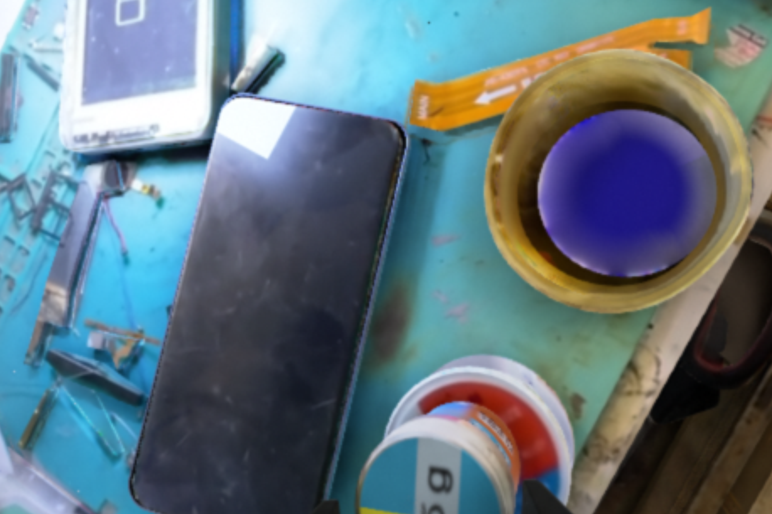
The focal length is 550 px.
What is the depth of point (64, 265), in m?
0.234
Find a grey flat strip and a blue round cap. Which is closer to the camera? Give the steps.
Grey flat strip: at (59, 270), depth ≈ 23.4 cm
Blue round cap: at (658, 198), depth ≈ 15.6 cm
Comparison: 15.6 < 23.4
Closer: blue round cap
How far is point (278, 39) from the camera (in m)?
0.222
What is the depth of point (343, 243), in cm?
19.6
